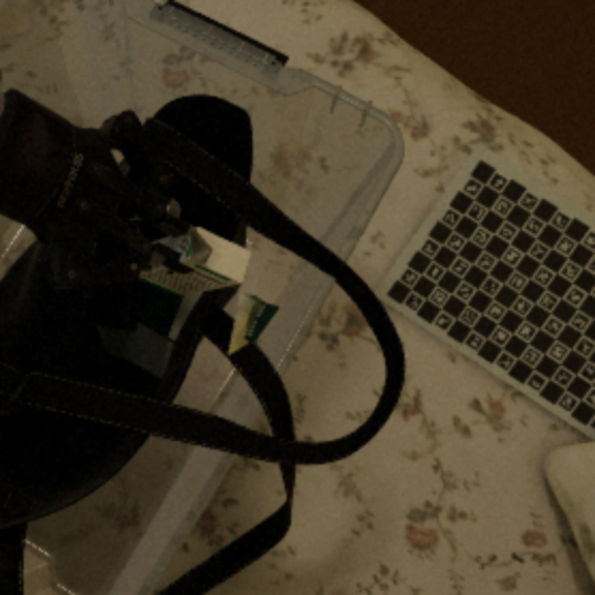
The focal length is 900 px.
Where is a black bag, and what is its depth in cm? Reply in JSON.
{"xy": [18, 371], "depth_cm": 76.5}
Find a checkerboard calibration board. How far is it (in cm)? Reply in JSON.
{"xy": [546, 311], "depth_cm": 97.9}
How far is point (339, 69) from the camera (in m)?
1.053
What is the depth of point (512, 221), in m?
0.985
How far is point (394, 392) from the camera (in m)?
0.729
